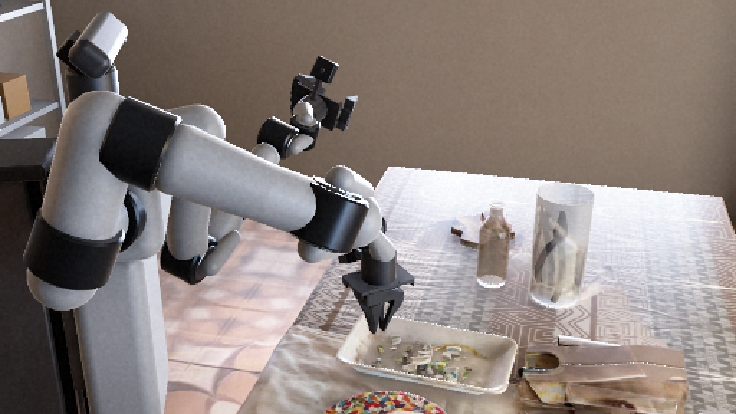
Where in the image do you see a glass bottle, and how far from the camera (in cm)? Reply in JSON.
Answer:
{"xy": [488, 273], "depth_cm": 159.2}

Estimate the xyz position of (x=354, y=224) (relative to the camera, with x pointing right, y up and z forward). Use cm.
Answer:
(-1.5, -2.0, 95.0)

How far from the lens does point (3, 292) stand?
1065 mm

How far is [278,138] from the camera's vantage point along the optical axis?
153.7 cm

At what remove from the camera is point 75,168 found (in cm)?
87.4

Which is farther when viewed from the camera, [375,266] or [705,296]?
[705,296]

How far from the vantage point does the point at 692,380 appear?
52.75 inches

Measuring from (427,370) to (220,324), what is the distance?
175.9 cm

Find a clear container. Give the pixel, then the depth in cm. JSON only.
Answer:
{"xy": [562, 210], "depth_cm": 145.1}

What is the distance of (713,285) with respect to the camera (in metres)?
1.620

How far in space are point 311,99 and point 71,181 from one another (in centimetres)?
82.1

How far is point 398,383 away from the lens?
4.351ft

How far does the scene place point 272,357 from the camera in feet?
4.559

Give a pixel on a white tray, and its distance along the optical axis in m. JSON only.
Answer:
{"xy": [486, 378], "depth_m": 1.332}

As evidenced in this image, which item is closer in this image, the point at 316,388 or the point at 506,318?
the point at 316,388

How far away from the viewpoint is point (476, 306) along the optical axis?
154.3 centimetres

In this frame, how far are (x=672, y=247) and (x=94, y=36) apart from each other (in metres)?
1.279

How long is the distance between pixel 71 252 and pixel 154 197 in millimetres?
137

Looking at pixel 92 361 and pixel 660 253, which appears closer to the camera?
pixel 92 361

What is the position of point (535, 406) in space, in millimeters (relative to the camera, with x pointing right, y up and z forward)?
(255, -303, 1280)
